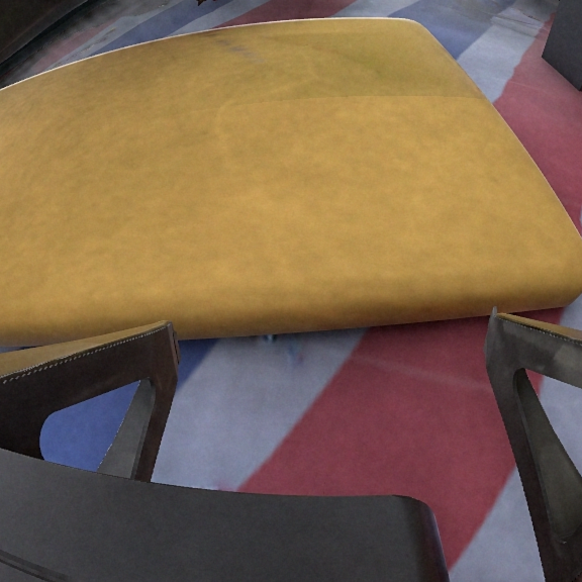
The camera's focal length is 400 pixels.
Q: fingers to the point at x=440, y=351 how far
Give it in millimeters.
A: 55 millimetres
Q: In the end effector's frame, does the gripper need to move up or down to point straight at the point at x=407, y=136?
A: up
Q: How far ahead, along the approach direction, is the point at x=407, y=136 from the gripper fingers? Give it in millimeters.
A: 84 millimetres
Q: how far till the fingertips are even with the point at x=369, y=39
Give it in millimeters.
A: 164 millimetres
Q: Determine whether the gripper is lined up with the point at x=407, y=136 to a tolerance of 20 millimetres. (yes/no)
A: no
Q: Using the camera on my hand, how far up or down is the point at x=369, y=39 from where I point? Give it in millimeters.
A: up 107 millimetres
